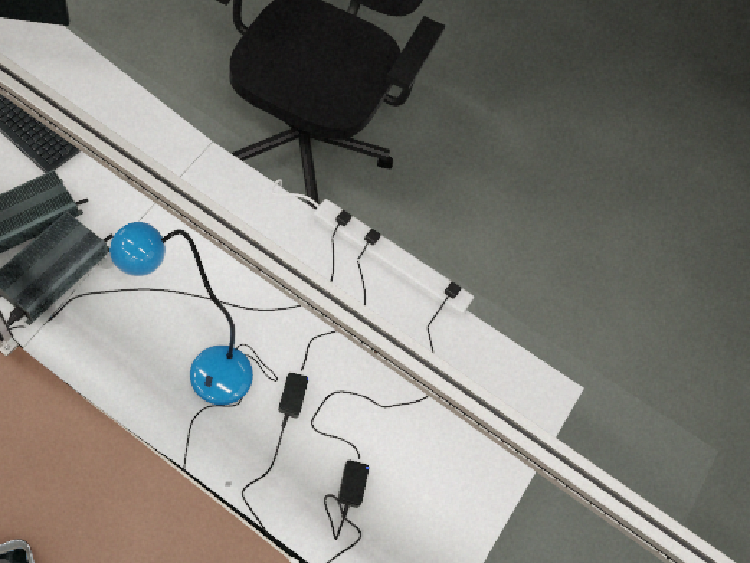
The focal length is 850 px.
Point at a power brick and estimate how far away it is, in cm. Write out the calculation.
Position in the image: (291, 393)
Edges: (288, 414), (298, 374)
Size in pixels = sqrt((298 - 288)^2 + (414 - 374)^2) = 41 px
Physical size: about 9.2 cm
Distance = focal length * physical size / size in pixels = 850 * 9.2 / 41 = 190.7 cm
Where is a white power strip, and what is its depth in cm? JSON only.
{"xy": [434, 285], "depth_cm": 199.6}
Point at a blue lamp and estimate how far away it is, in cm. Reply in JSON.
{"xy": [226, 373], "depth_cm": 184.2}
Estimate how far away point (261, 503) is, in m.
1.756
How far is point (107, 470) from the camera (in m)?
1.752
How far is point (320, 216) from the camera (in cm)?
205.3
